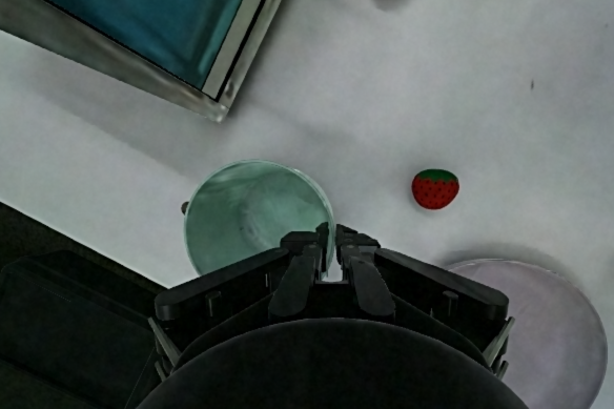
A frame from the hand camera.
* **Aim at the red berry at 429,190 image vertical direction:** up
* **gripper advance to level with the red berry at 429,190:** 1.0 cm
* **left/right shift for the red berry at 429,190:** right 9.6 cm
